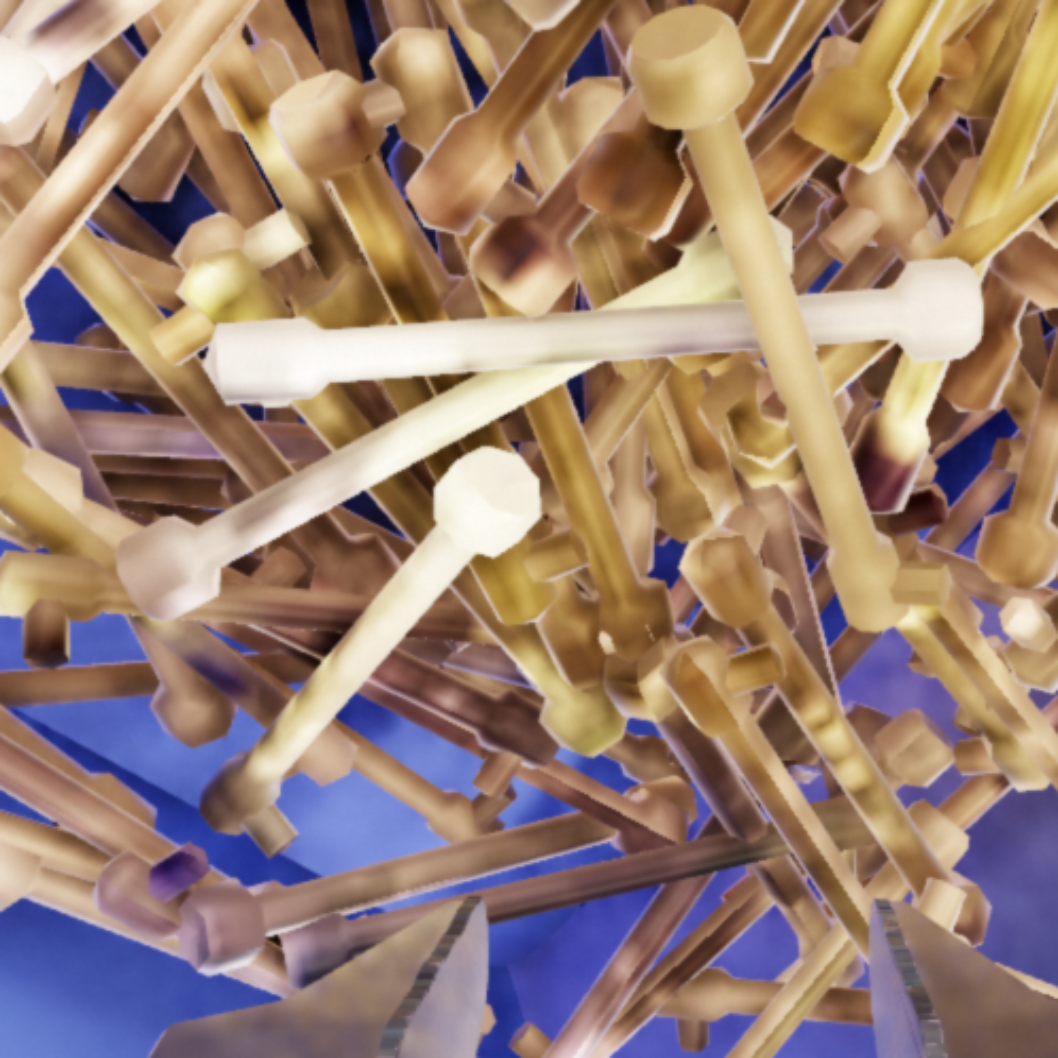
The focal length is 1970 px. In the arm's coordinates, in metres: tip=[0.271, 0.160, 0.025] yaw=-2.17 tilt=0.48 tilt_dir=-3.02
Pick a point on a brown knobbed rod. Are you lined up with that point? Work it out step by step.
Brown knobbed rod: at (674, 75)
Where the gripper would land: (409, 338)
Error right in the picture ≈ 0.022 m
Error up in the picture ≈ 0.038 m
Picture right, in the arm's axes = (cos(yaw), sin(yaw)) = (cos(-2.17), sin(-2.17)) = (-0.564, -0.826)
Picture up, in the arm's axes = (-sin(yaw), cos(yaw)) = (0.826, -0.564)
Move = error right * picture right + error up * picture up = 0.022 * (-0.564, -0.826) + 0.038 * (0.826, -0.564) = (0.019, -0.040) m
New position = tip + move = (0.271, 0.160) + (0.019, -0.040) = (0.290, 0.120) m
Length of the move = sqrt(0.019^2 + (-0.040)^2) = 0.044 m
Lined up (within 0.02 m)? 0.044 >= 0.02, so no
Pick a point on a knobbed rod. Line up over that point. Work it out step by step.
Knobbed rod: at (168, 587)
Where the gripper would land: (409, 338)
Error right in the picture ≈ -0.030 m
Error up in the picture ≈ -0.022 m
Picture right, in the arm's axes = (cos(yaw), sin(yaw)) = (cos(-2.17), sin(-2.17)) = (-0.564, -0.826)
Picture up, in the arm's axes = (-sin(yaw), cos(yaw)) = (0.826, -0.564)
Move = error right * picture right + error up * picture up = -0.030 * (-0.564, -0.826) + (-0.022) * (0.826, -0.564) = (-0.001, 0.037) m
New position = tip + move = (0.271, 0.160) + (-0.001, 0.037) = (0.270, 0.197) m
Length of the move = sqrt((-0.001)^2 + 0.037^2) = 0.037 m
Lined up before the move (within 0.02 m)? 0.037 >= 0.02, so no
